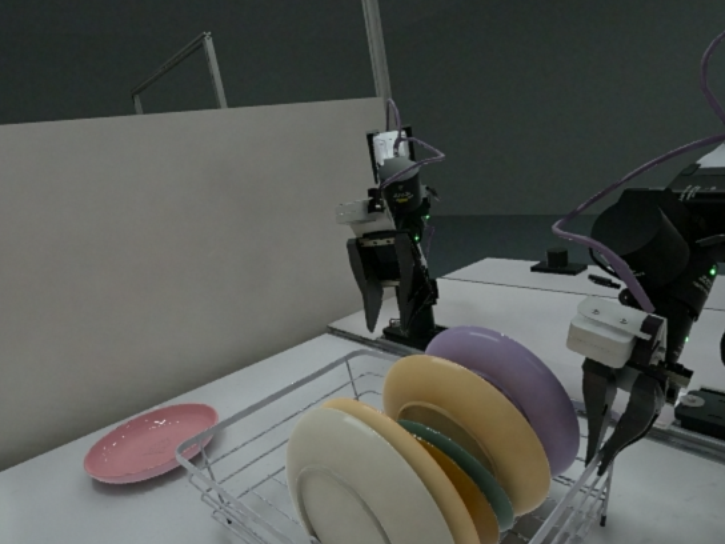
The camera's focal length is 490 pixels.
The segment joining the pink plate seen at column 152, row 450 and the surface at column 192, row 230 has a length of 45.0 cm.
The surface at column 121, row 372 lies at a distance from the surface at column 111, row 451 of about 20.8 cm.
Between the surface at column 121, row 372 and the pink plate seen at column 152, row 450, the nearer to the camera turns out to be the pink plate seen at column 152, row 450.
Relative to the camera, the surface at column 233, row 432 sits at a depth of 80.9 cm.
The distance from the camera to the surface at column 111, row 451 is 80.5 cm.
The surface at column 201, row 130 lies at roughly 103.8 cm from the camera.
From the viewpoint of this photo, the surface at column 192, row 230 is 104.1 cm away.
